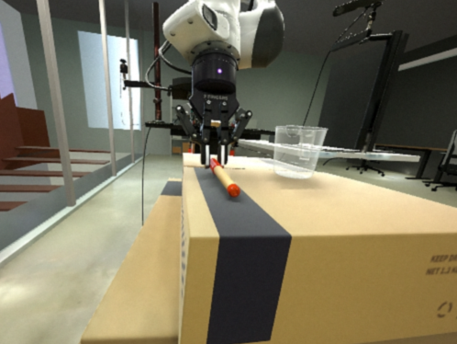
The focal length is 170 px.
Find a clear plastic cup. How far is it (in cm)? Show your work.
Pixel: (298, 150)
Edges: (298, 178), (302, 126)
Span in pixels = √((302 − 298)² + (178 − 126)²) = 52 px
Physical span ≈ 8.4 cm
Distance = focal length × physical span ÷ span in pixels = 170 × 8.4 ÷ 52 = 27.5 cm
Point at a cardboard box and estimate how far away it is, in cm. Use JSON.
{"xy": [241, 296], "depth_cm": 12.4}
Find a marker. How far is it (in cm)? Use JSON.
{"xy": [224, 180], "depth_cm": 20.4}
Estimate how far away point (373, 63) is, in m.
0.90
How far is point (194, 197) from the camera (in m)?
0.18
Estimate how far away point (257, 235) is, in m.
0.12
